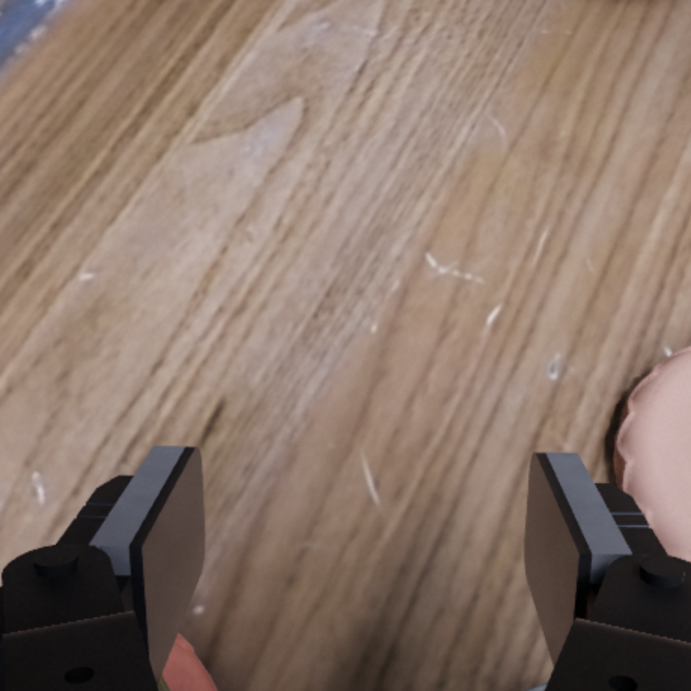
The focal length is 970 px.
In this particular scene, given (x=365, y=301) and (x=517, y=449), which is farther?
(x=365, y=301)

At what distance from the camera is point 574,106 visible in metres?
0.328

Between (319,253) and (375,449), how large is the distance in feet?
0.217

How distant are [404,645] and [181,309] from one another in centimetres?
11.6

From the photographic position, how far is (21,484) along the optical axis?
0.261 metres

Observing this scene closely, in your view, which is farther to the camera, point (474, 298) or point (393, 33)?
point (393, 33)

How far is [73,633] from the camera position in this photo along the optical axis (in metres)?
0.090

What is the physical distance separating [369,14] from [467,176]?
7.7cm

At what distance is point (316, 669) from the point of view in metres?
0.239

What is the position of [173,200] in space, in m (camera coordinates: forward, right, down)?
(0.306, -0.053, -0.045)

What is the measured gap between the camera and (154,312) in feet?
0.942

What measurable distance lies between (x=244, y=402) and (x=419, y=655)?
0.277 feet

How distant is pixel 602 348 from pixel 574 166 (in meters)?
0.067

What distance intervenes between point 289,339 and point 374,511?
5.8cm

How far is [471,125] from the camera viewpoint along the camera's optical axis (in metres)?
0.323

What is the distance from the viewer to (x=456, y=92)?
1.081ft

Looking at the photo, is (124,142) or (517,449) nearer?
(517,449)

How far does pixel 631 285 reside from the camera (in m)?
0.294

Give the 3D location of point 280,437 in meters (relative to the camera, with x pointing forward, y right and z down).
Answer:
(0.269, -0.018, 0.025)

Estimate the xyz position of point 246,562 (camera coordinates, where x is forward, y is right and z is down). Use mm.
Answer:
(252, -26, 57)

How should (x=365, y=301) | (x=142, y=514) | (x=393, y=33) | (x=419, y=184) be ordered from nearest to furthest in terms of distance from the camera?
(x=142, y=514)
(x=365, y=301)
(x=419, y=184)
(x=393, y=33)

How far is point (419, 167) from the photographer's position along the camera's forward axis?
314 mm

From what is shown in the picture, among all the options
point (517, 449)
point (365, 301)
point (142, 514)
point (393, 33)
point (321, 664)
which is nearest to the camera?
point (142, 514)
